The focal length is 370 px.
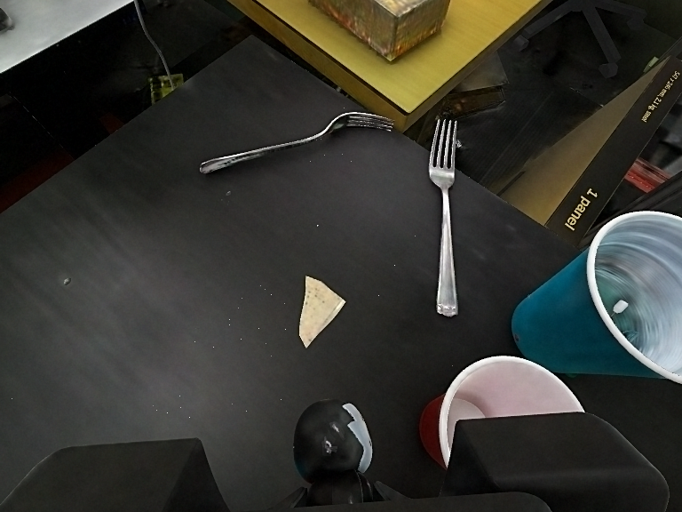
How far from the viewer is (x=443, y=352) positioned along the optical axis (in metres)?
0.289

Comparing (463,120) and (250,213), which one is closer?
(250,213)

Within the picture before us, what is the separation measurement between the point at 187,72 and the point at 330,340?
1390 millimetres

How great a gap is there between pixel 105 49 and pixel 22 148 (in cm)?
47.5

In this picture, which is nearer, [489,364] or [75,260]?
[489,364]

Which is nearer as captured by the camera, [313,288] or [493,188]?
[313,288]

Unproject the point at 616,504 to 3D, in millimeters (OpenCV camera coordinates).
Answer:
(30, 27, 40)

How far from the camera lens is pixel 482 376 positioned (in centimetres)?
21.4

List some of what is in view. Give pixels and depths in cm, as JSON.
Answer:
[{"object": "silver fork", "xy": [444, 296], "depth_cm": 30.4}, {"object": "dark toy", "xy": [337, 457], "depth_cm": 13.0}]

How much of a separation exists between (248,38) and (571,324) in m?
0.415

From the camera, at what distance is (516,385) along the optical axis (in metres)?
0.212

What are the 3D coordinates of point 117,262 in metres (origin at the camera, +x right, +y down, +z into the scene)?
(-0.182, 0.005, 0.298)

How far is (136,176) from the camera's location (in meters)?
0.330

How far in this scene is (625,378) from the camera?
0.291 meters

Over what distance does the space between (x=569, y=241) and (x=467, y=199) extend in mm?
170

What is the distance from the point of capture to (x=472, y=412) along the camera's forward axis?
238mm

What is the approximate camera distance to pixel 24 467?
0.790ft

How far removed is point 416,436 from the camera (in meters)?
0.264
